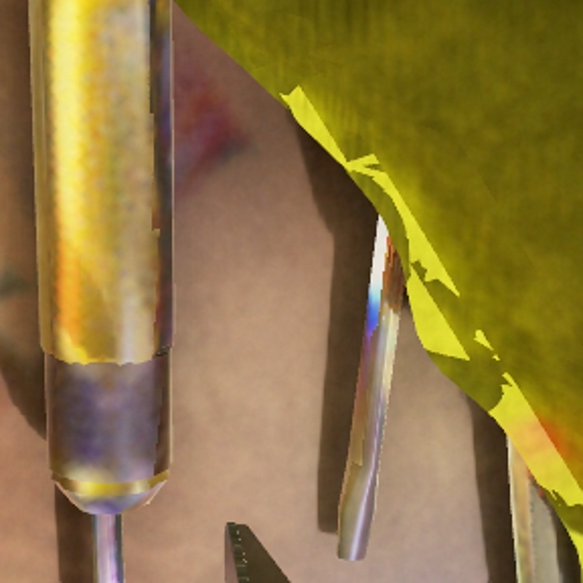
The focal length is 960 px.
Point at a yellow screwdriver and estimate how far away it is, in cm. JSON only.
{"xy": [112, 108], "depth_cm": 12.1}
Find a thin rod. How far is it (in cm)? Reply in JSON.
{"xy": [385, 328], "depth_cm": 14.1}
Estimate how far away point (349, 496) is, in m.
0.147
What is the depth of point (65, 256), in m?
0.125
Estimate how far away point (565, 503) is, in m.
0.141
